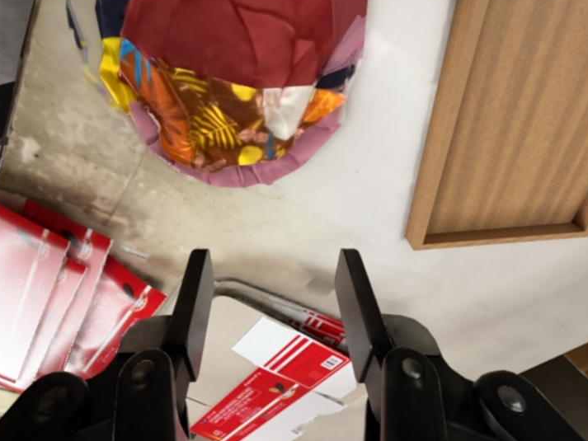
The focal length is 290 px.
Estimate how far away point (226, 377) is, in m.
0.42
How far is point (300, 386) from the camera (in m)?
0.41
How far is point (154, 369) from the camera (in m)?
0.07
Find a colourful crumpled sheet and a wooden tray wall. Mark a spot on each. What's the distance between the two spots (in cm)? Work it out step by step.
Colourful crumpled sheet: at (250, 45), depth ≈ 21.7 cm
Wooden tray wall: at (460, 58), depth ≈ 21.6 cm
Gap in the image plane ≈ 15.9 cm
Depth gap = 21.7 - 21.6 = 0.1 cm
Straight-line distance = sqrt(gap in the image plane^2 + depth gap^2) = sqrt(15.9^2 + 0.1^2) = 15.9 cm
